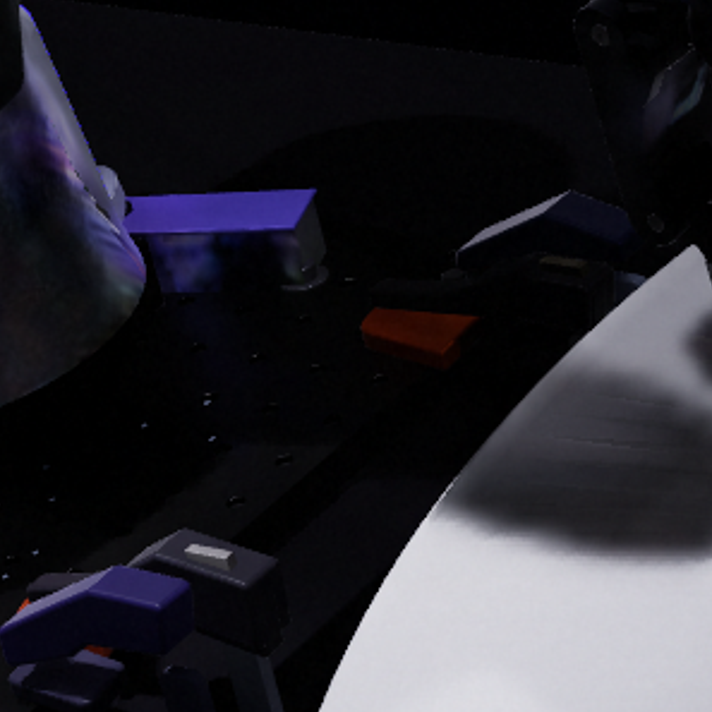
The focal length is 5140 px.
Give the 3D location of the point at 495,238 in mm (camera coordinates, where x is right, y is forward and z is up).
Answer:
(45, 1646, 38)

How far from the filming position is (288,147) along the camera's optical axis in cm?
184.5

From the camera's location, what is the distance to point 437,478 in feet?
5.291

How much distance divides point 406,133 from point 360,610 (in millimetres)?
313

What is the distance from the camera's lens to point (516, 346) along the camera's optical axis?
66.02 inches

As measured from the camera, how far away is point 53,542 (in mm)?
1604

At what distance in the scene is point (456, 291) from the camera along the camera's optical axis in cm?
163.4

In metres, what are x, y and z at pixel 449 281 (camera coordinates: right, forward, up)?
(0.030, 1.644, 0.024)

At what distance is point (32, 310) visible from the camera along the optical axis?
1634mm

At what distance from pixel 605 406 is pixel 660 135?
13.01 inches

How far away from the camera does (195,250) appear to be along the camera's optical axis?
1724 millimetres

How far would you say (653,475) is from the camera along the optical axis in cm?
142.1

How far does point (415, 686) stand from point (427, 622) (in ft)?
0.098

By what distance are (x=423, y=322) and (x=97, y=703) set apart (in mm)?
217

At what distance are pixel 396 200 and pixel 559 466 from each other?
36.4cm

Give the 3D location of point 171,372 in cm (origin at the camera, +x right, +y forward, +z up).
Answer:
(-6.0, 168.6, -0.6)

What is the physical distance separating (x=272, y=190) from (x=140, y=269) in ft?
0.467

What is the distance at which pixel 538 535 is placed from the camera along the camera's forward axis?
1409 mm
